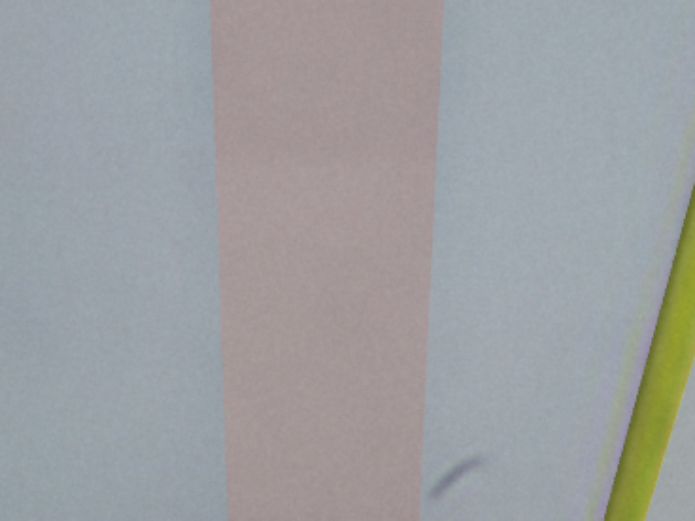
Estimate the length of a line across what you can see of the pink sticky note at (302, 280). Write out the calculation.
Actual size ≈ 2.0 cm
Edge pixels: (219, 280), (430, 280)
Apparent size = 430 - 219 = 211 px
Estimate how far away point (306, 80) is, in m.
0.07
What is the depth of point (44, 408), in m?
0.14
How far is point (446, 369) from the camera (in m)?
0.13
